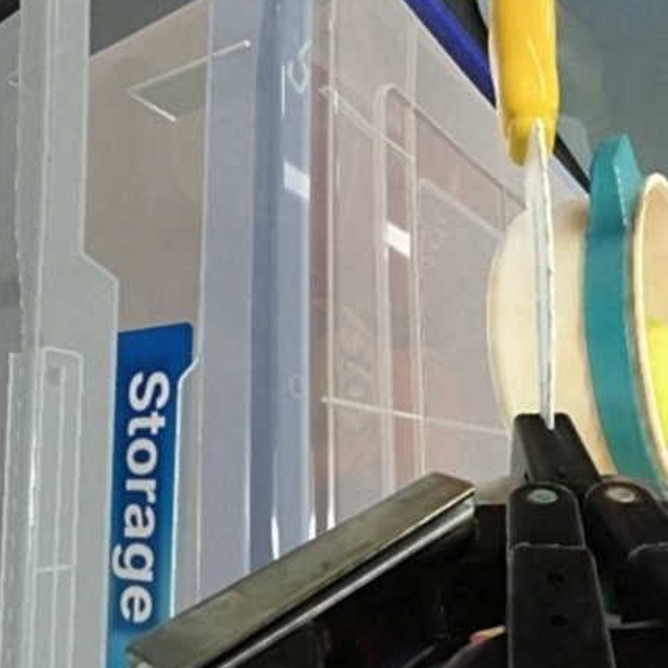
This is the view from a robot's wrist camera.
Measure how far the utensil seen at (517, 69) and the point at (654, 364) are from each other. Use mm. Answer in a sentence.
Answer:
In the real scene, the utensil seen at (517, 69) and the point at (654, 364) are separated by 130 mm, point to point.
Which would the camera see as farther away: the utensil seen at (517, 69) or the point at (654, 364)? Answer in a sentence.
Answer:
In terms of distance to the camera, between the utensil seen at (517, 69) and the point at (654, 364) the larger belongs to the point at (654, 364).
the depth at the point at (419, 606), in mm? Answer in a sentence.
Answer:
Looking through the camera, the point at (419, 606) is about 117 mm away.
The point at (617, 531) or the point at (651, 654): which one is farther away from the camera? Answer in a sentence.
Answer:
From the camera's viewpoint, the farther of the point at (617, 531) and the point at (651, 654) is the point at (617, 531).
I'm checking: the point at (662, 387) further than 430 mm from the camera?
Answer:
no
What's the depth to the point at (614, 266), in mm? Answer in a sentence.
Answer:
Measured from the camera, the point at (614, 266) is 244 mm away.
